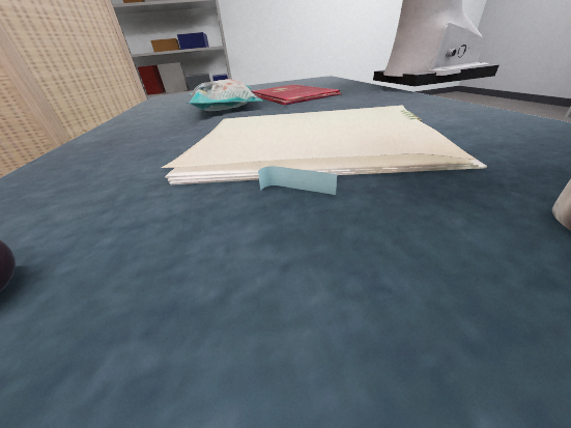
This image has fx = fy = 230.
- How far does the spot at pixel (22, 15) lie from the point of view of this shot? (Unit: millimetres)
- Around 764 mm.
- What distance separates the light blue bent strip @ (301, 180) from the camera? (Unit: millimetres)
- It's 200 mm away.
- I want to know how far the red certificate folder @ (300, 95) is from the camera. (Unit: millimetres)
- 556 mm from the camera.
